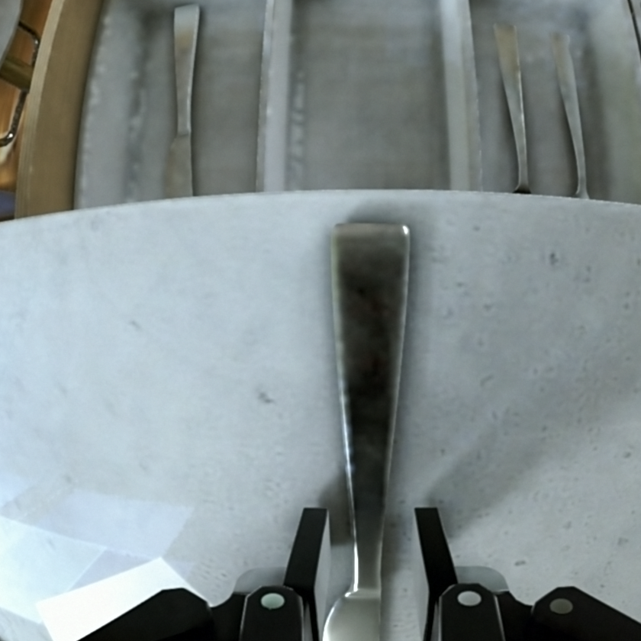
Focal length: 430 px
Q1. What's the distance from my viewpoint to pixel (x=433, y=66)?
A1. 25.1 centimetres

Q2. Guess how far pixel (x=151, y=504) is from the lens.
A2. 12.8 centimetres

Q3. Find the distance between pixel (x=613, y=291) and the camera.
A3. 10.5 centimetres

Q4. I'd like to know which is nearer the camera: pixel (x=465, y=17) or pixel (x=578, y=365).
A4. Pixel (x=578, y=365)

Q5. Could you estimate how far pixel (x=23, y=334) is from the camera?
A5. 12.7 centimetres

Q6. What is the distance between pixel (x=151, y=504) and pixel (x=500, y=318), measured point to point?
A6. 12.3 centimetres

Q7. How far is pixel (x=500, y=318) from me, looking through this camera?
A7. 11.0 centimetres

